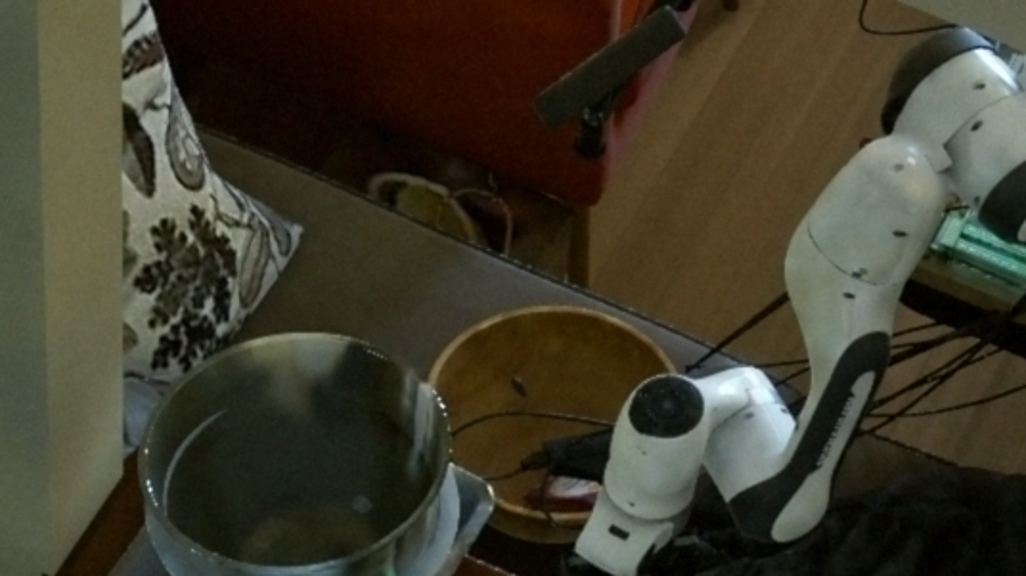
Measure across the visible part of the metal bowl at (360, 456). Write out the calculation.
Real size ~ 25.9 cm
Edges: (141, 433), (438, 507)
Size in pixels = sqrt((438 - 141)**2 + (507 - 433)**2) = 306 px
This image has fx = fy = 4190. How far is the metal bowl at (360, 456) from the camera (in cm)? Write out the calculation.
Distance = focal length * real size / size in pixels = 4190 * 25.9 / 306 = 354.6 cm
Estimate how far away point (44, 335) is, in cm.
331.7
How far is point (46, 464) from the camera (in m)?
3.461
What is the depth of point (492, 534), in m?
4.427
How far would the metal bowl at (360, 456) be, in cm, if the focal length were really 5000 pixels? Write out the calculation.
Distance = focal length * real size / size in pixels = 5000 * 25.9 / 306 = 423.2 cm
